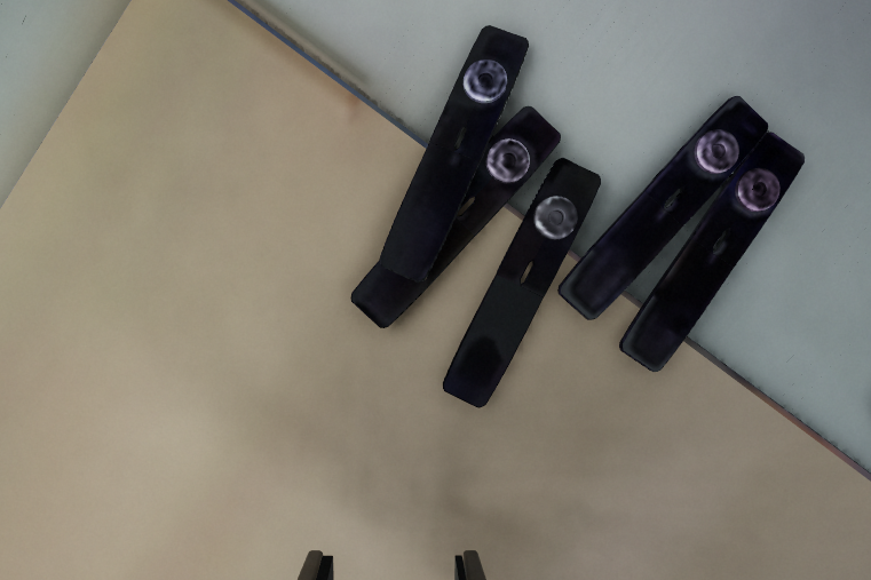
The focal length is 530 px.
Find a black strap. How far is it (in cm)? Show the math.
Location: (671, 293)
Endpoints: (636, 361), (787, 142)
Apparent size = √((787 - 636)² + (361 - 142)²) = 266 px
Real size ≈ 9.4 cm
Distance = focal length · real size / apparent size = 530 · 9.4 / 266 = 18.7 cm
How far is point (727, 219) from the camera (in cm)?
18.8
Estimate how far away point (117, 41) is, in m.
0.186
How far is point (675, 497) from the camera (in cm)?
19.9
